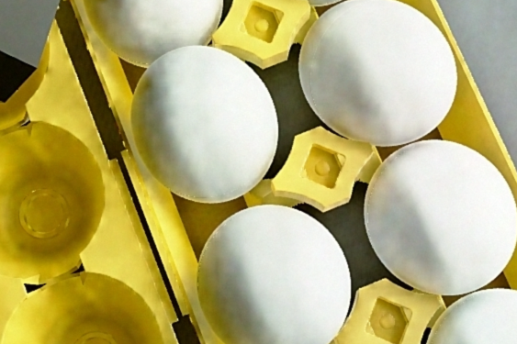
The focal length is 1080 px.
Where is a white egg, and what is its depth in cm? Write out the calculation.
Position in the image: (265, 267)
Edges: (216, 228), (330, 341)
Span in the image = sqrt((330 - 216)^2 + (341 - 228)^2) = 161 px
Actual span: about 4.1 cm
Depth = focal length * actual span / span in the image = 1080 * 4.1 / 161 = 27.5 cm
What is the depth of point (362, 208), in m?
0.317
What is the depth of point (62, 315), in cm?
29.8
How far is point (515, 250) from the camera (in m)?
0.297
